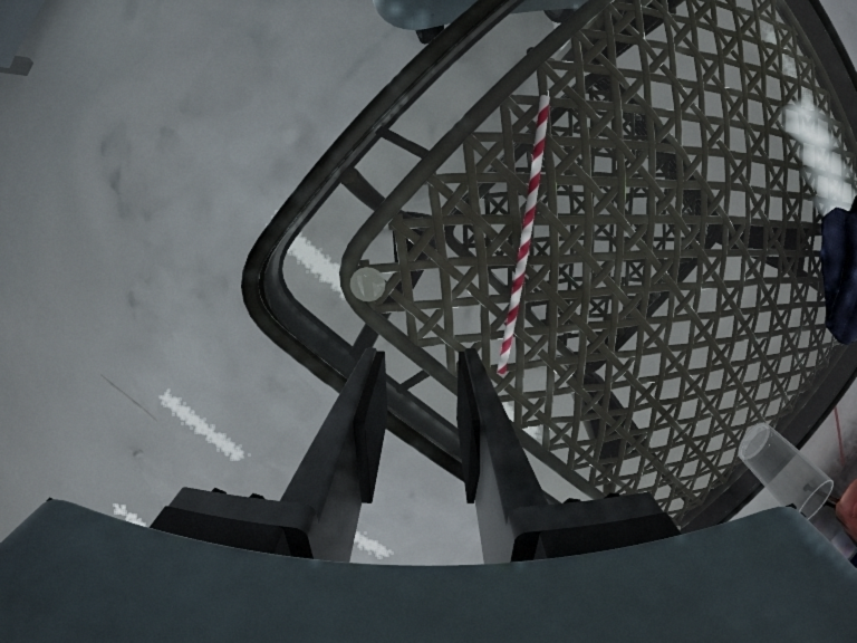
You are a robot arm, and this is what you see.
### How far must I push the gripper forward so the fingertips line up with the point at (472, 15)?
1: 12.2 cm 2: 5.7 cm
1

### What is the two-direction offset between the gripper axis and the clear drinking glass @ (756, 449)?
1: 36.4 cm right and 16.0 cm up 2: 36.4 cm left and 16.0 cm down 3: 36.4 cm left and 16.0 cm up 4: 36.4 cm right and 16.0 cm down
4

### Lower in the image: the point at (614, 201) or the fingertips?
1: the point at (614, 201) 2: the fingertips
2

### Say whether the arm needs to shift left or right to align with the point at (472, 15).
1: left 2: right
2

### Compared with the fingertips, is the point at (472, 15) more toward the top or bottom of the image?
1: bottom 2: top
2

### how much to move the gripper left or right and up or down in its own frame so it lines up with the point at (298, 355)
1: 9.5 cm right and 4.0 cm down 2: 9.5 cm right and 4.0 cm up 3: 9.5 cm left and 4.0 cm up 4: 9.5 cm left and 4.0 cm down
4

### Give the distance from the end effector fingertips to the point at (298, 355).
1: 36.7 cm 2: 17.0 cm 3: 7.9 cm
2

